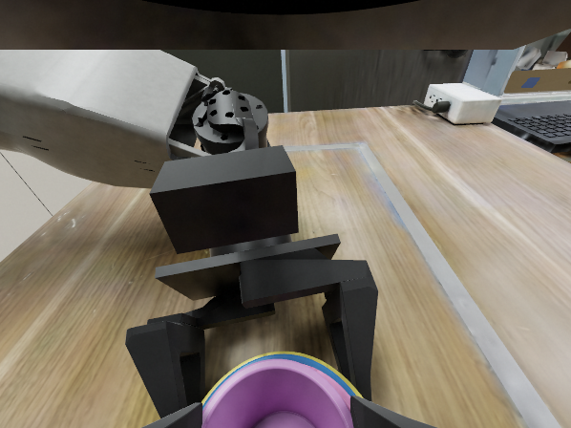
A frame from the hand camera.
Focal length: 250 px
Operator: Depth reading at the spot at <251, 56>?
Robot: About 151.6 cm.
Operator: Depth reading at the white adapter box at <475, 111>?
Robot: About 47.1 cm.
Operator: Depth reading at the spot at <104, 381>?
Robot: About 16.7 cm.
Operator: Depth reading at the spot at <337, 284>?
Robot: About 13.2 cm.
